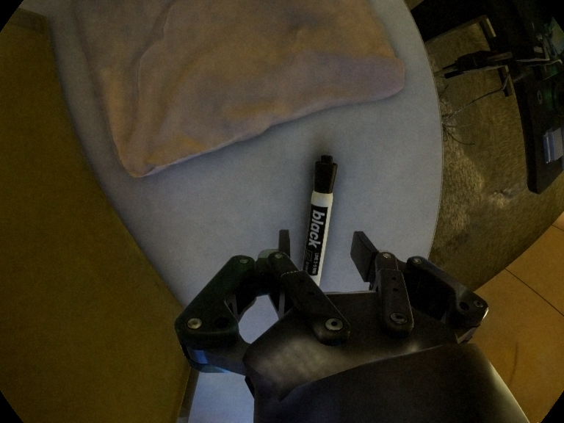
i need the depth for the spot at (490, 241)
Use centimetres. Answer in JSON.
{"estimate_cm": 106.2}
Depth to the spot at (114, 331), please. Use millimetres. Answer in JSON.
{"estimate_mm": 125}
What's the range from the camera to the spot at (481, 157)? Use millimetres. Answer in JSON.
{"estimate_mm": 893}
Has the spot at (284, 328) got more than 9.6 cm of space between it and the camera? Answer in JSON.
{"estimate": false}
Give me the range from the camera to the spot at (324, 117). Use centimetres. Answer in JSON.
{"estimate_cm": 17.4}
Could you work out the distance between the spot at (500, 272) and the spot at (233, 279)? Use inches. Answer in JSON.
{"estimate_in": 80.6}
